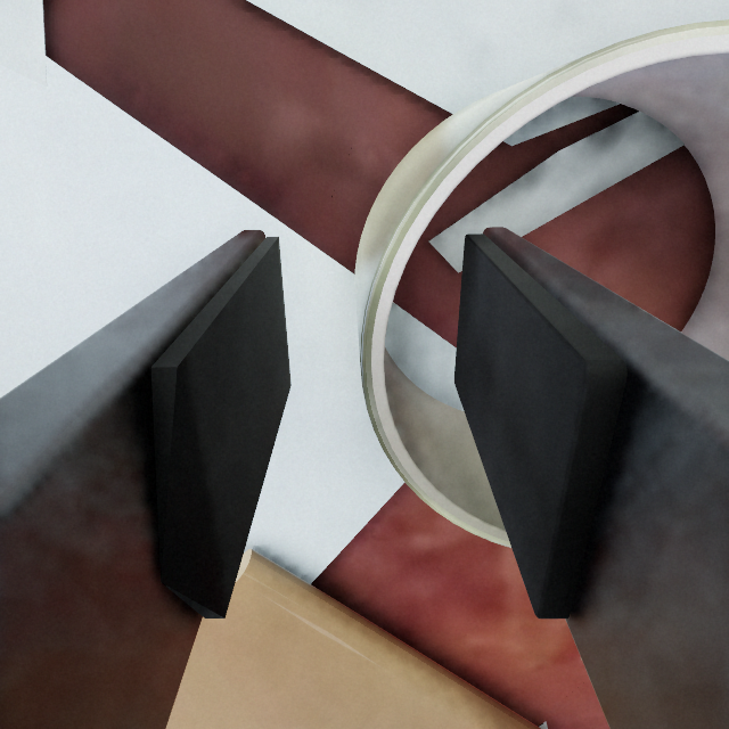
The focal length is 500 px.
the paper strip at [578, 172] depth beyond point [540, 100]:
49 millimeters
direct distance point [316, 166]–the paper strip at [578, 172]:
58 millimeters
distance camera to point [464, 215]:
117 millimeters
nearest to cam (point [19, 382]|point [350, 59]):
point [350, 59]
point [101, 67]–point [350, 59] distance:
52 millimeters
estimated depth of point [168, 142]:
109 millimeters
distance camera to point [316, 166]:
113 millimeters
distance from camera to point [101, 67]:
105 millimeters
